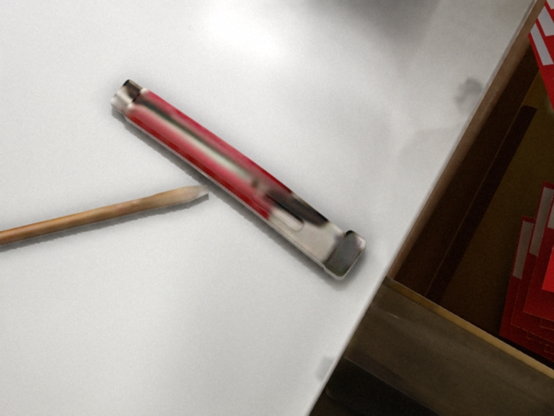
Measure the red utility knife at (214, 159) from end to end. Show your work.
Actual size ≈ 14.3 cm
Edges: (118, 90), (355, 262)
Apparent size = √((355 - 118)² + (262 - 90)²) = 293 px
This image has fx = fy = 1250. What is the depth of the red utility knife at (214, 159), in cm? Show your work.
Depth = focal length · actual size / apparent size = 1250 · 14.3 / 293 = 61.0 cm
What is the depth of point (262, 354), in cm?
58.5
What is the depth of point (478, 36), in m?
0.623
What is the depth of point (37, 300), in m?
0.593
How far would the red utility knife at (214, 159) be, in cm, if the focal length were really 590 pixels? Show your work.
Depth = focal length · actual size / apparent size = 590 · 14.3 / 293 = 28.8 cm
